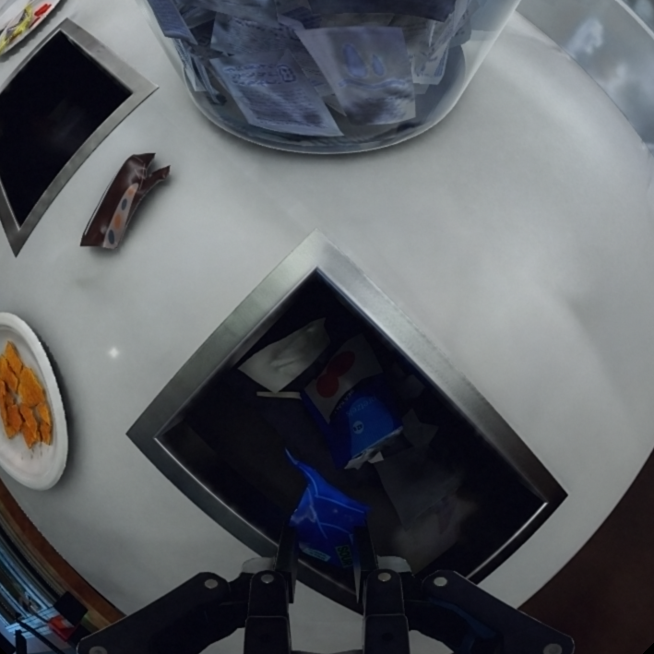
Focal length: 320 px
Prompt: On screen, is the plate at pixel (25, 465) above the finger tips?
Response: yes

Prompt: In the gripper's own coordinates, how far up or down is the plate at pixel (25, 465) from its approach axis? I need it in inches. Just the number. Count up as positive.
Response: -1.1

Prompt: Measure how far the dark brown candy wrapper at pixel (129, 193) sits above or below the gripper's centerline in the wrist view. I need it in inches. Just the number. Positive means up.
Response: +7.2

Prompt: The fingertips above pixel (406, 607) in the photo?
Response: yes

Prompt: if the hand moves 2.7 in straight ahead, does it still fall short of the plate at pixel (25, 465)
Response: no

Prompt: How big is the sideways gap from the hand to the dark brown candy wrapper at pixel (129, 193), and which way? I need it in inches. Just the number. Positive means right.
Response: -5.0

